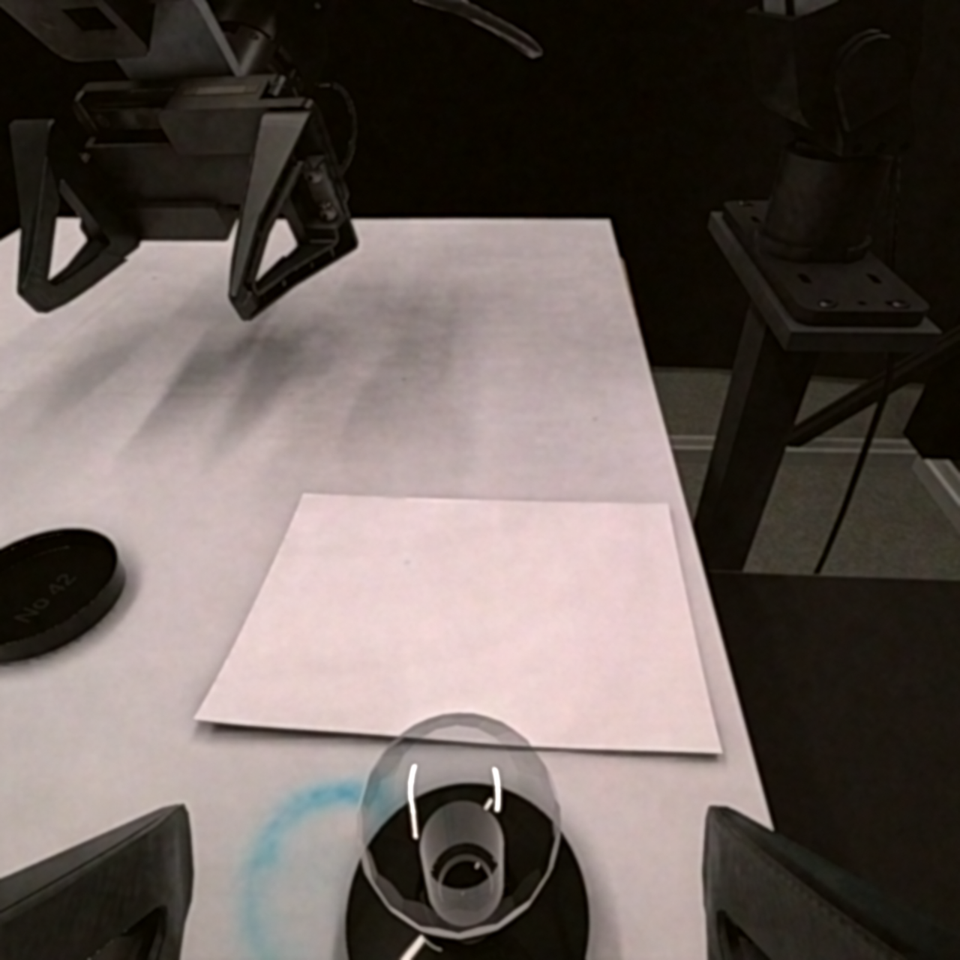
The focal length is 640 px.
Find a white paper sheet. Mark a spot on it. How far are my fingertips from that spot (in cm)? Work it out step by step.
Where the fingertips would meet: at (441, 853), depth ≈ 8.6 cm
White paper sheet: at (424, 627), depth ≈ 21.0 cm
Ahead = object depth - fingertip depth = 21.0 - 8.6 = 12.4 cm
Right of the fingertips ≈ -1.3 cm
Down from the fingertips ≈ -0.2 cm
Straight-line distance = √(ahead² + right² + down²) = √(12.4² + (-1.3)² + (-0.2)²) = 12.5 cm
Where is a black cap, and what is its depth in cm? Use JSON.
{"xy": [46, 606], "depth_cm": 22.0}
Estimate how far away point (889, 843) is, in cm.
32.4
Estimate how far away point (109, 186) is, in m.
0.309
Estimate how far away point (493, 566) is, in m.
0.231
